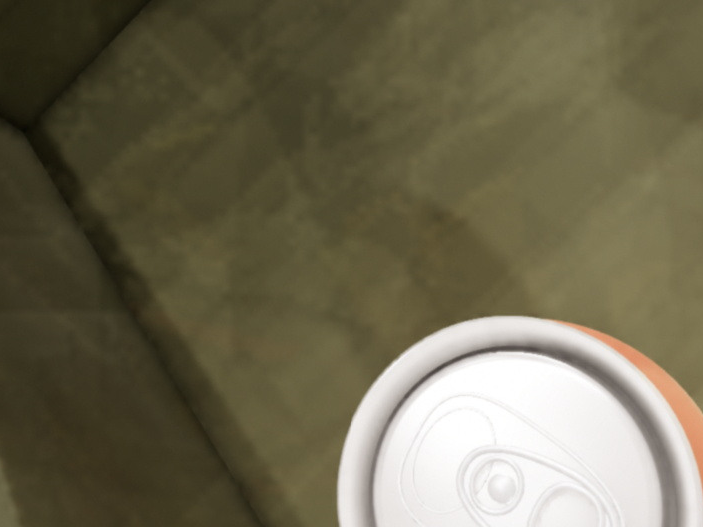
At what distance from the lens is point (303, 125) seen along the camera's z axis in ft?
1.030

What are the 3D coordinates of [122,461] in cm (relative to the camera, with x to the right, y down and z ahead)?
(-7.1, 6.1, 19.8)

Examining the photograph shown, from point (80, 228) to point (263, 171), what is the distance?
4.60 inches

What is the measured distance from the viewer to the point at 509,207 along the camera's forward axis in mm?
248

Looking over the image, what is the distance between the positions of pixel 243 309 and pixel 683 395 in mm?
206

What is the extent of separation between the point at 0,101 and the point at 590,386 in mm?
412

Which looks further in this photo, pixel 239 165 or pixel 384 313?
pixel 239 165

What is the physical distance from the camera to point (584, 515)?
0.094m

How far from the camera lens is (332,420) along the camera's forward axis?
0.800 ft

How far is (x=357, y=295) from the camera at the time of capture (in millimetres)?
261

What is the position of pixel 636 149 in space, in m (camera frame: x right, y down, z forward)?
(0.103, -0.041, 0.236)

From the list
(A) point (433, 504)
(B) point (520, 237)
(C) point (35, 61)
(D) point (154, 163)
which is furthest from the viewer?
(C) point (35, 61)

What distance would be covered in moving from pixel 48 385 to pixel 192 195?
148 mm

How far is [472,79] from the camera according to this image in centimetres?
28.1

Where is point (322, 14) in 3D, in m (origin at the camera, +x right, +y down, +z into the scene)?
(-0.016, -0.130, 0.341)

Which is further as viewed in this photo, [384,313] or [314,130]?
[314,130]

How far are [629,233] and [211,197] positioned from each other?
19.3 cm

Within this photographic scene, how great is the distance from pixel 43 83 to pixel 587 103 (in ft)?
1.087

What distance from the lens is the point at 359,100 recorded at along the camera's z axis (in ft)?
0.999

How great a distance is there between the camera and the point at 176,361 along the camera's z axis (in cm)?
28.8

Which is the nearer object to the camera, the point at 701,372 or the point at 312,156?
the point at 701,372

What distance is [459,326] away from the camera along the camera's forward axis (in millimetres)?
110

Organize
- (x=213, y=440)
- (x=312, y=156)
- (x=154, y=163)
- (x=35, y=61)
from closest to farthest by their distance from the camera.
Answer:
(x=213, y=440) < (x=312, y=156) < (x=154, y=163) < (x=35, y=61)
